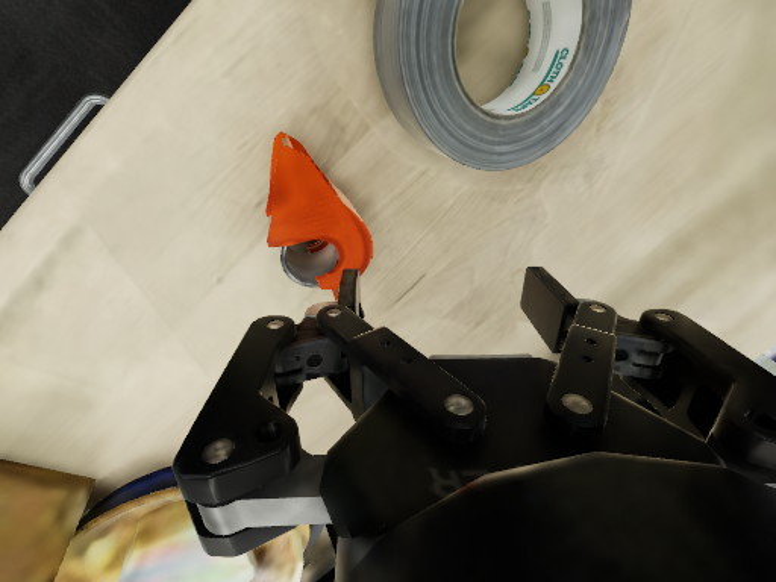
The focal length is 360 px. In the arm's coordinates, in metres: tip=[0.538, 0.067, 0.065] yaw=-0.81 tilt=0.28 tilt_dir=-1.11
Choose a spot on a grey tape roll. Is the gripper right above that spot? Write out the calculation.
Grey tape roll: at (428, 84)
Spot straight below the gripper: (377, 206)
Error right in the picture ≈ 0.016 m
Error up in the picture ≈ 0.080 m
Picture right, in the arm's axes = (cos(yaw), sin(yaw)) = (cos(-0.81), sin(-0.81)) = (0.689, -0.724)
Picture up, in the arm's axes = (-sin(yaw), cos(yaw)) = (0.724, 0.689)
Move = error right · picture right + error up · picture up = 0.016 · (0.689, -0.724) + 0.080 · (0.724, 0.689) = (0.069, 0.044) m
Goal = tip + move = (0.538, 0.067) + (0.069, 0.044) = (0.607, 0.111) m
Distance to move = √(0.069² + 0.044²) = 0.082 m
Lined up (within 0.02 m)? 0.082 ≥ 0.02, so no
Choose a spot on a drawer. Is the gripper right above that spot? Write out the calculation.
Drawer: at (90, 100)
Spot straight below the gripper: (377, 206)
Error right in the picture ≈ -0.197 m
Error up in the picture ≈ 0.067 m
Picture right, in the arm's axes = (cos(yaw), sin(yaw)) = (cos(-0.81), sin(-0.81)) = (0.689, -0.724)
Picture up, in the arm's axes = (-sin(yaw), cos(yaw)) = (0.724, 0.689)
Move = error right · picture right + error up · picture up = -0.197 · (0.689, -0.724) + 0.067 · (0.724, 0.689) = (-0.087, 0.189) m
Goal = tip + move = (0.538, 0.067) + (-0.087, 0.189) = (0.451, 0.256) m
Distance to move = √((-0.087)² + 0.189²) = 0.208 m
Lined up (within 0.02 m)? 0.208 ≥ 0.02, so no
